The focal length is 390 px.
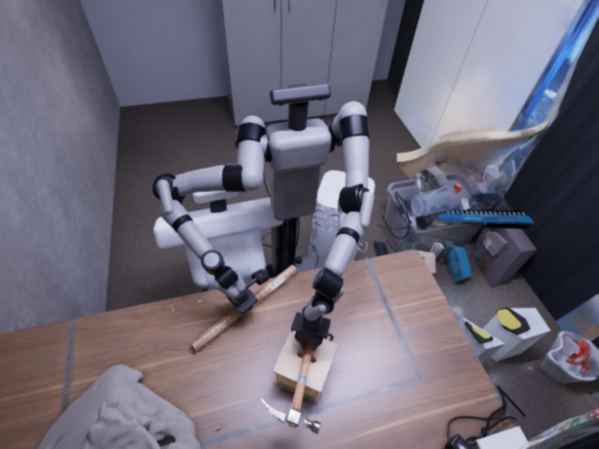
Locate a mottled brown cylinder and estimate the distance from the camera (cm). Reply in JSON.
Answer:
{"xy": [213, 331], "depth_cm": 124.1}

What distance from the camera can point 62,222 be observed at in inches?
73.00

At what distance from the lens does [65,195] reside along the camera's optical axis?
1.941 metres

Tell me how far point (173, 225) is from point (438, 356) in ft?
3.076

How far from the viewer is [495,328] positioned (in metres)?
2.014

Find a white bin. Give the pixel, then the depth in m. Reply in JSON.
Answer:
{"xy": [567, 351], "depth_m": 2.147}

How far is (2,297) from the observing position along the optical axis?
1.291 meters

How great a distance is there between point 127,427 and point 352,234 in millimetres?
727

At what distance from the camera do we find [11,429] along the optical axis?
1.069m

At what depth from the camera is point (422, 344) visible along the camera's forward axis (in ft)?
4.181

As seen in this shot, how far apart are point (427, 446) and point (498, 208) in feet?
5.767

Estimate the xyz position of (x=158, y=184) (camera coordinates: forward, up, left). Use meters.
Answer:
(1.174, 0.121, 0.428)

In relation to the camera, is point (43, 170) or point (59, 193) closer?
point (43, 170)

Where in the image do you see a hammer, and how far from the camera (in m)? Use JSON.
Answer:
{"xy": [292, 419], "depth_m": 0.996}

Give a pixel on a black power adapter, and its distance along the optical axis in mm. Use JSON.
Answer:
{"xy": [462, 443], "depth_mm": 1049}

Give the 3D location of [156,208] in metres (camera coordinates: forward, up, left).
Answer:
(2.742, 0.116, 1.012)

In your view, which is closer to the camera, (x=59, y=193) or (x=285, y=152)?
(x=285, y=152)

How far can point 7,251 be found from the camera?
1.369m

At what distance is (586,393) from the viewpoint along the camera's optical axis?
205.2 cm

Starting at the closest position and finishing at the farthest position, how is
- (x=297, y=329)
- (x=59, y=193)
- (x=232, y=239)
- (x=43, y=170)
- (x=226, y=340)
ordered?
1. (x=297, y=329)
2. (x=226, y=340)
3. (x=232, y=239)
4. (x=43, y=170)
5. (x=59, y=193)

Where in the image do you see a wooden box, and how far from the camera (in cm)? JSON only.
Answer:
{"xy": [323, 367], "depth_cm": 110.3}

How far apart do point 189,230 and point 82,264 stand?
1184 millimetres
